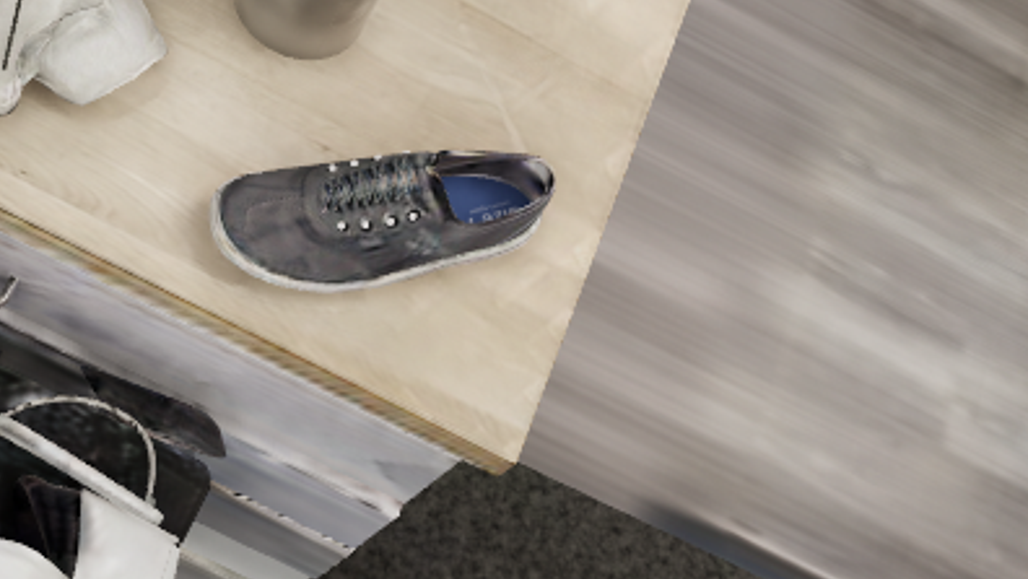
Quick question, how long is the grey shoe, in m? 0.243
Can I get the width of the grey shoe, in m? 0.090
